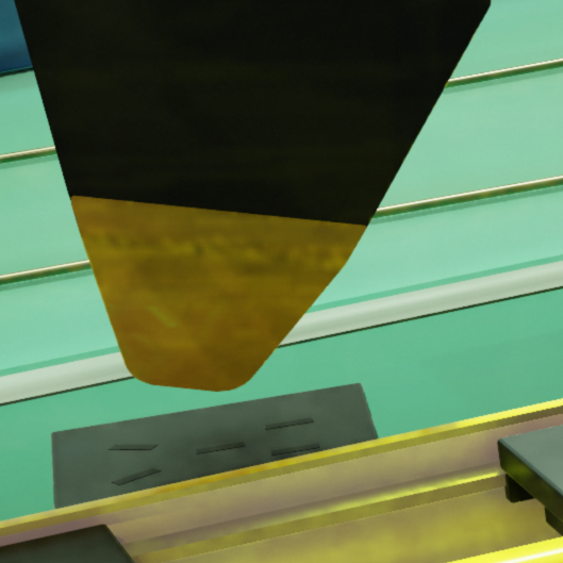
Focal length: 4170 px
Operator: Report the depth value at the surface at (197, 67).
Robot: around 49.6 centimeters
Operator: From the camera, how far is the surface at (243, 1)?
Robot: around 49.4 centimeters
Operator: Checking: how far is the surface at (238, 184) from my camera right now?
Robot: around 50.0 centimeters
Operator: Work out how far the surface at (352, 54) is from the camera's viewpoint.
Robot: around 49.7 centimeters
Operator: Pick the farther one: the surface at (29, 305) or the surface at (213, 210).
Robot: the surface at (29, 305)
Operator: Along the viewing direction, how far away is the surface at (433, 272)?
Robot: around 75.9 centimeters
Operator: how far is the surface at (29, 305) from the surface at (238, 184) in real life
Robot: around 28.2 centimeters
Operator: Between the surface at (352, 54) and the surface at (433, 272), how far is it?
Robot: around 26.4 centimeters
